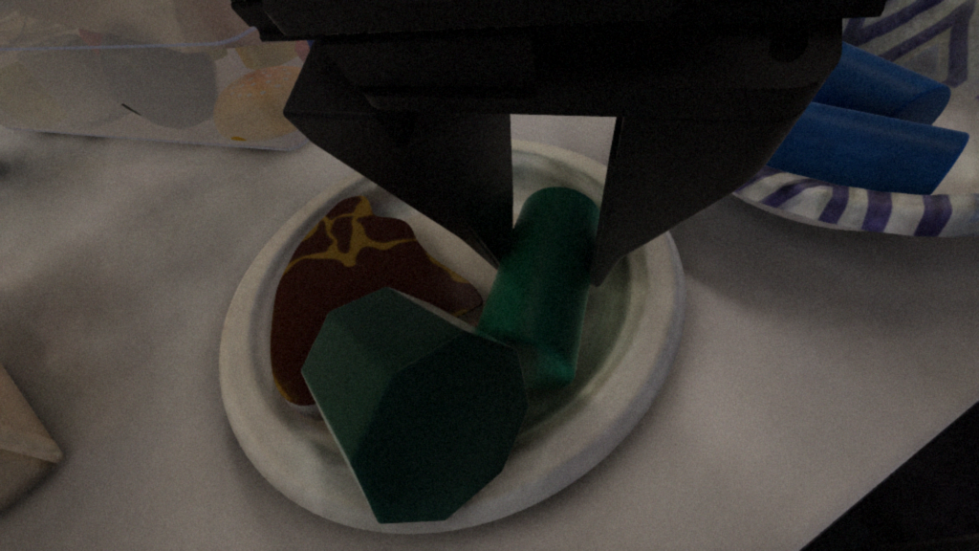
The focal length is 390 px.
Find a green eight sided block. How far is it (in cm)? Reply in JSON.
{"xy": [456, 404], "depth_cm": 7.6}
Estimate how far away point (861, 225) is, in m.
0.10
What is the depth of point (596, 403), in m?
0.09
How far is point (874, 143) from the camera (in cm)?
11.8
